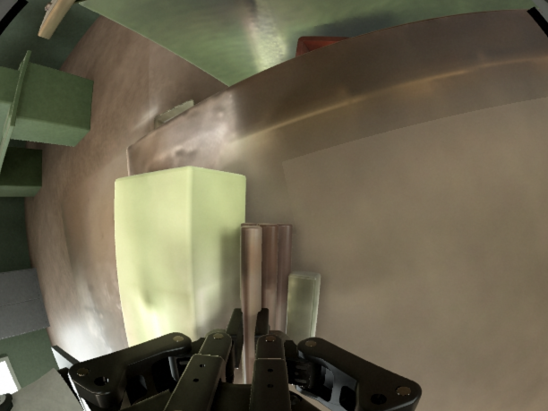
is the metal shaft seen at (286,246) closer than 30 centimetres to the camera Yes.
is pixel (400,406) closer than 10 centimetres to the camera Yes.
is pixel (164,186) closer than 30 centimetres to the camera Yes.
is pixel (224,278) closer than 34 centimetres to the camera Yes.
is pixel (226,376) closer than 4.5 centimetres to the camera No.
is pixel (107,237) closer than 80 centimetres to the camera No.
